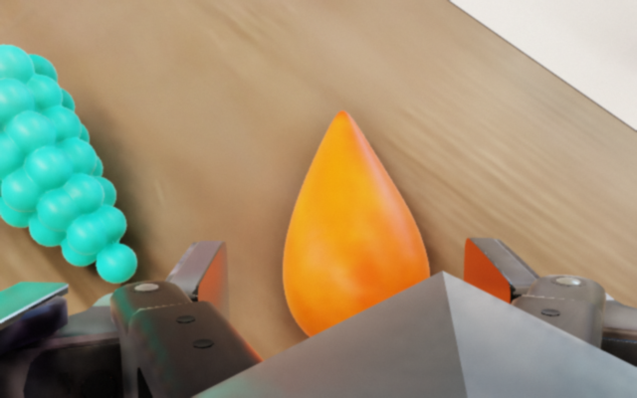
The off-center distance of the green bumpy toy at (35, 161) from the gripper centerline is 8.2 cm to the left.
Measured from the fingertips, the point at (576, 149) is 10.6 cm away.
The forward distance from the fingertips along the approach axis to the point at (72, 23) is 10.4 cm.
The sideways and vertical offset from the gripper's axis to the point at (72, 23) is 9.5 cm to the left and 6.5 cm up.
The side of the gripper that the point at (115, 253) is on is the left.
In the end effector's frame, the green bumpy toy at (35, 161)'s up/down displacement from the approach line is 2.4 cm up.
